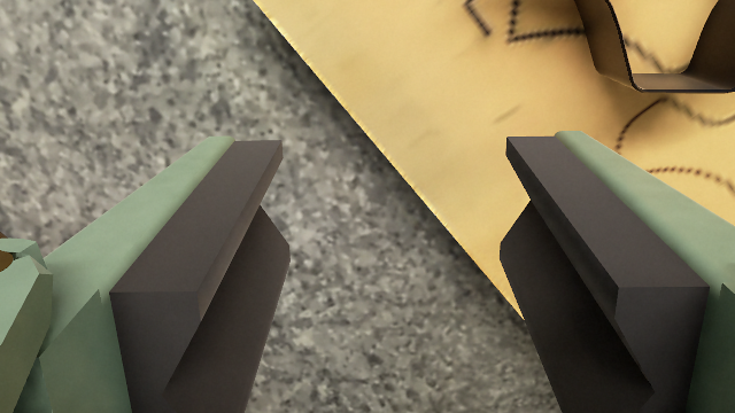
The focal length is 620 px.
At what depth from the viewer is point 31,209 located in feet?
0.588

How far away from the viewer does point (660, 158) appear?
152 millimetres

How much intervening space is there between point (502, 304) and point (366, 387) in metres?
0.051

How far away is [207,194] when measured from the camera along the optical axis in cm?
7.6

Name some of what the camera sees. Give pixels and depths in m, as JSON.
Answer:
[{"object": "bent dark strip", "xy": [713, 59], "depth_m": 0.134}]

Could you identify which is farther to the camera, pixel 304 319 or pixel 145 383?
pixel 304 319

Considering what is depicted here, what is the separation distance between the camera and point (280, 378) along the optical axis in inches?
7.79

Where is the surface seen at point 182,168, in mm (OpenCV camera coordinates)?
(-25, -5, 83)

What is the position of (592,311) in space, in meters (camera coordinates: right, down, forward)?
(0.025, 0.012, 0.071)

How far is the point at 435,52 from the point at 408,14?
0.011m

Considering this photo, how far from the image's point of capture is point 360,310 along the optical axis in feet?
0.620

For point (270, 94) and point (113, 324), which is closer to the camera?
point (113, 324)

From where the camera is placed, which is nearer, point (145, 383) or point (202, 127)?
point (145, 383)

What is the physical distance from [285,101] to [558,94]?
0.070 m

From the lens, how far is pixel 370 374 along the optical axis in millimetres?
197

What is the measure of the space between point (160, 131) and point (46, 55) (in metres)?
0.034

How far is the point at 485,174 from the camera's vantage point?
154 mm

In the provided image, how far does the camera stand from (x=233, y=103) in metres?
0.168
